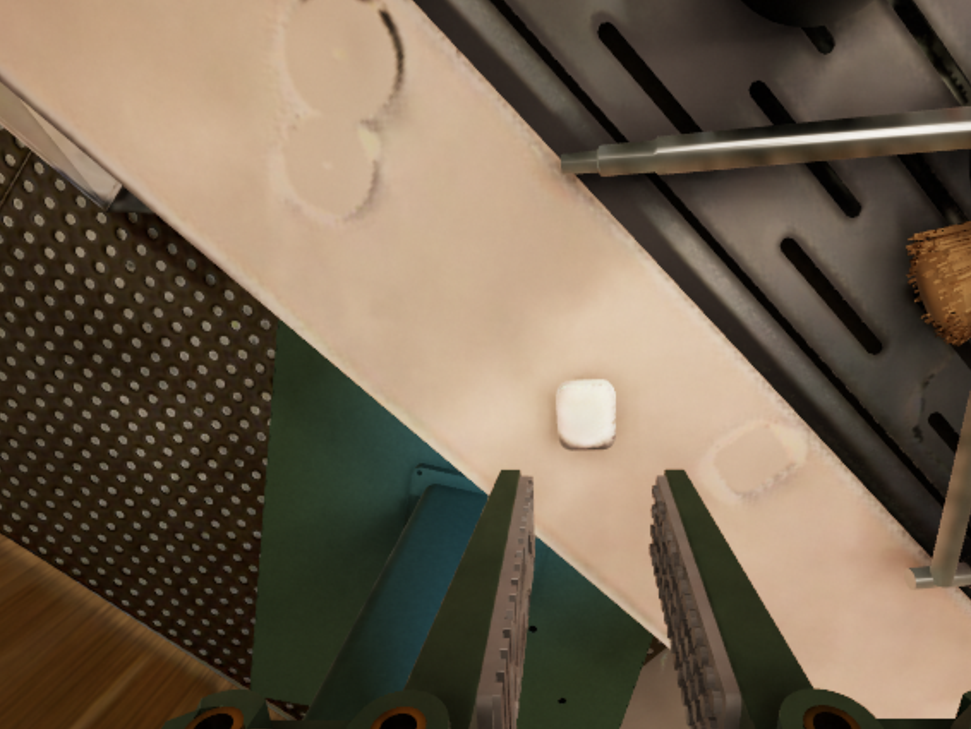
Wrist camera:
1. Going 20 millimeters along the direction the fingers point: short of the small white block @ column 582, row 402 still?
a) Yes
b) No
a
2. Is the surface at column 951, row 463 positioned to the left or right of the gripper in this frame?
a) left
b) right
b
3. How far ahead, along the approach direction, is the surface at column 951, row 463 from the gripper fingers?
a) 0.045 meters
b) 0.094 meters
a
